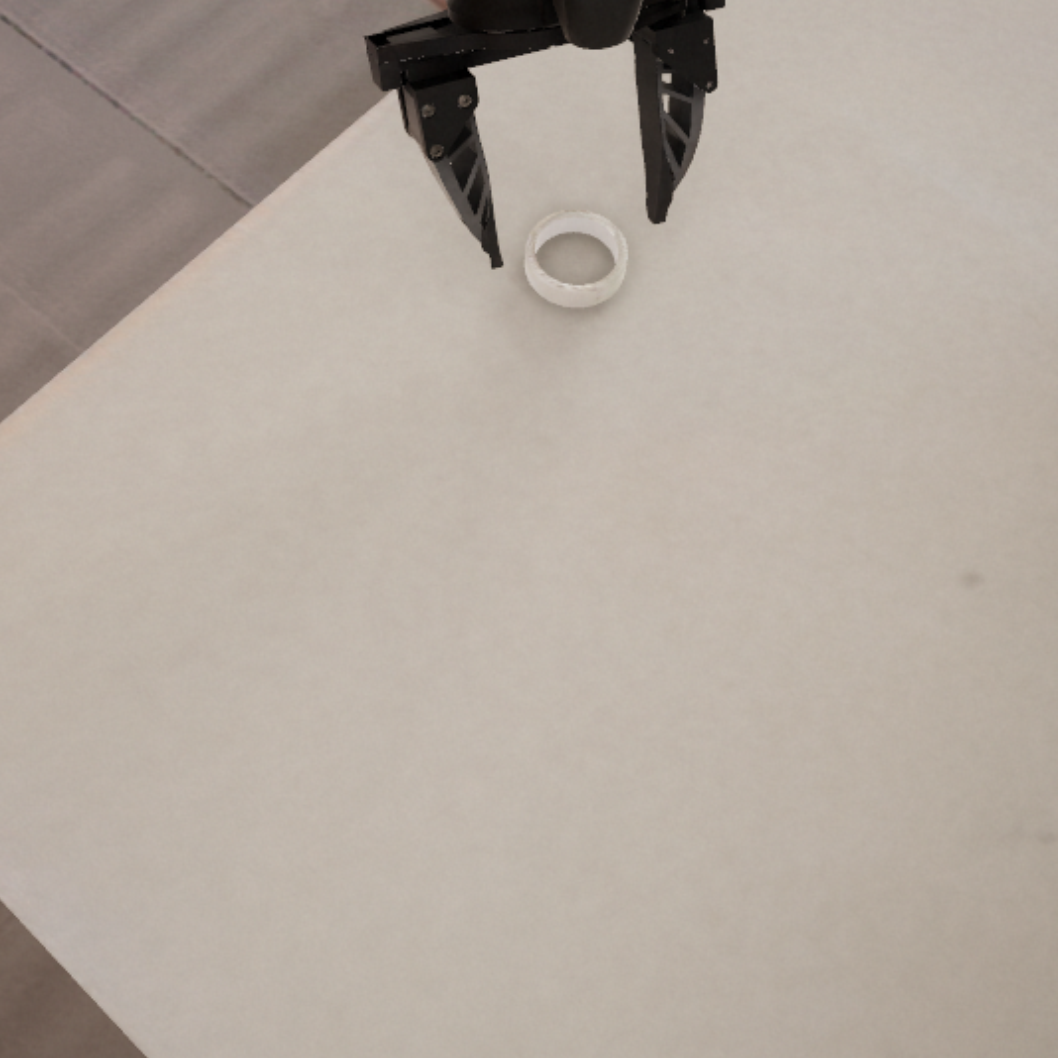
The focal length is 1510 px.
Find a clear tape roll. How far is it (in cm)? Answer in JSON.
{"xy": [547, 226], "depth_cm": 67.7}
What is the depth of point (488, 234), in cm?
63.1
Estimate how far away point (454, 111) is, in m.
0.593
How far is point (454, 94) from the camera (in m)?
0.590
